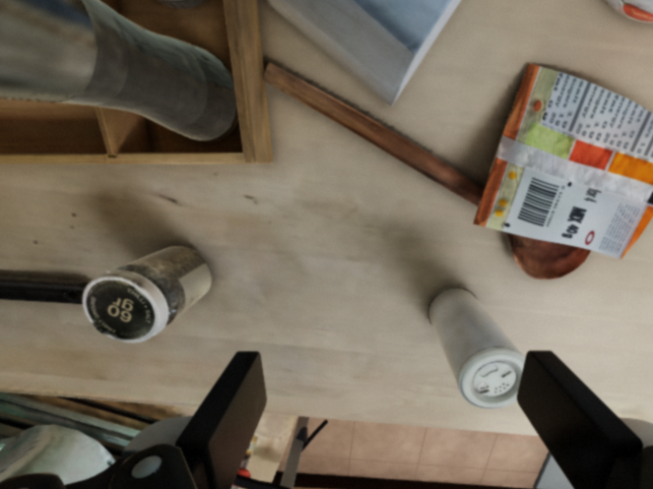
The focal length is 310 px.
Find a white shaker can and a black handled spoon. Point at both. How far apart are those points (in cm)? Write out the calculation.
White shaker can: at (460, 316), depth ~ 25.5 cm
Black handled spoon: at (38, 285), depth ~ 29.2 cm
Gap in the image plane ~ 38.2 cm
Depth gap = 29.2 - 25.5 = 3.7 cm
Distance = sqrt(gap in the image plane**2 + depth gap**2) = sqrt(38.2**2 + 3.7**2) = 38.4 cm
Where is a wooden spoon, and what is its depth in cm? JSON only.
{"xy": [321, 99], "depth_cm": 23.7}
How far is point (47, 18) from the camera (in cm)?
9.9
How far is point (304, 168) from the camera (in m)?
0.27
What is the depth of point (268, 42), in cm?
23.4
